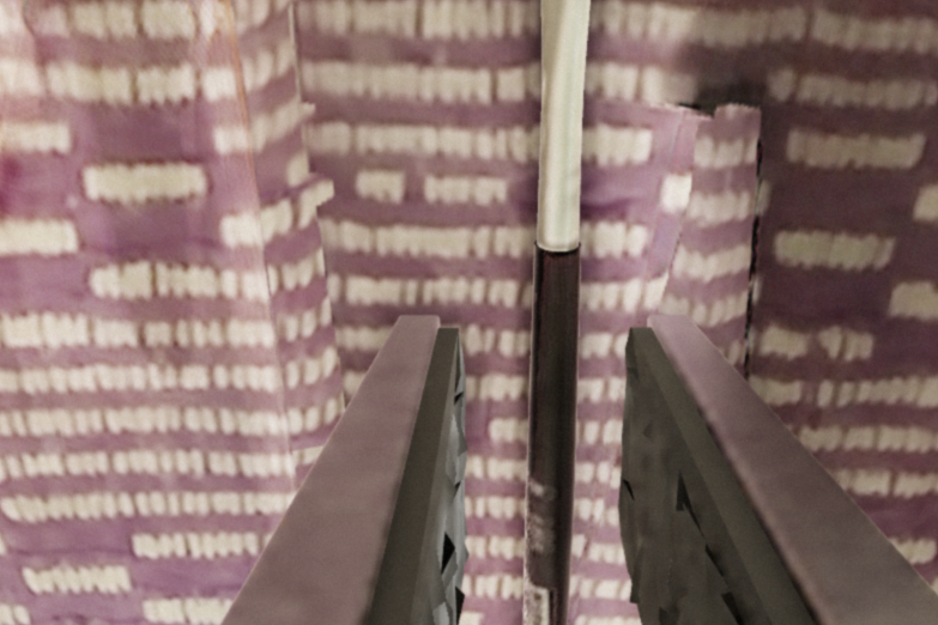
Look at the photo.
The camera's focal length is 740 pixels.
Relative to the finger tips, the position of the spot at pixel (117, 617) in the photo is lower.
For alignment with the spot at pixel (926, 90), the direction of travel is right.
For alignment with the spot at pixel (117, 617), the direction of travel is left.
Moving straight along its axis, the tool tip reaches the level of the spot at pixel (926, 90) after 0.01 m.
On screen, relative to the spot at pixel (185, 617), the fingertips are higher.
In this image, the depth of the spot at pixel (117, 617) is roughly 0.10 m.
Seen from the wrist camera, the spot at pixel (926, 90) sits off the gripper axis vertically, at 0.03 m up.
